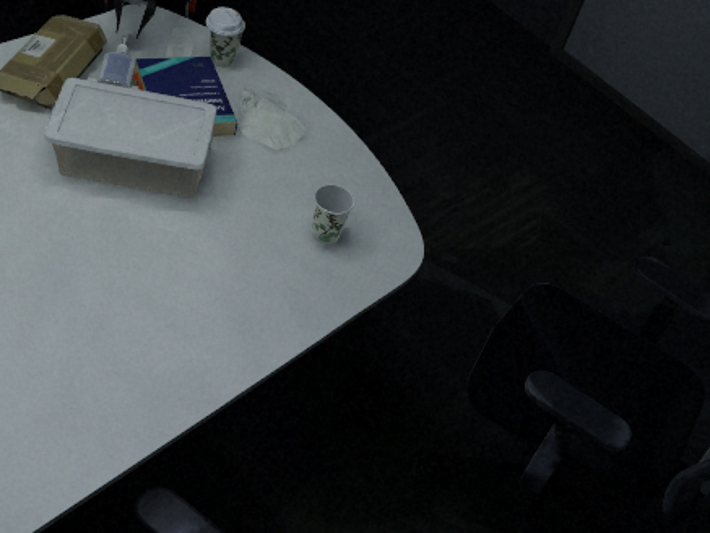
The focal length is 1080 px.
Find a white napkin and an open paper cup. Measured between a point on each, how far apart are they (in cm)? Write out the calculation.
White napkin: at (280, 125), depth ≈ 256.5 cm
Open paper cup: at (325, 220), depth ≈ 228.4 cm
Gap across the image ≈ 26.3 cm
Depth gap = 256.5 - 228.4 = 28.1 cm
Distance = √(gap across the image² + depth gap²) = √(26.3² + 28.1²) = 38.5 cm
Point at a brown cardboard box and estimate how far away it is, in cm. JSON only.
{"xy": [62, 36], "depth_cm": 252.4}
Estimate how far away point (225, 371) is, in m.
2.066
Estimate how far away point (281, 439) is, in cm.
283.5
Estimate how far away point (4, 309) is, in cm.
204.5
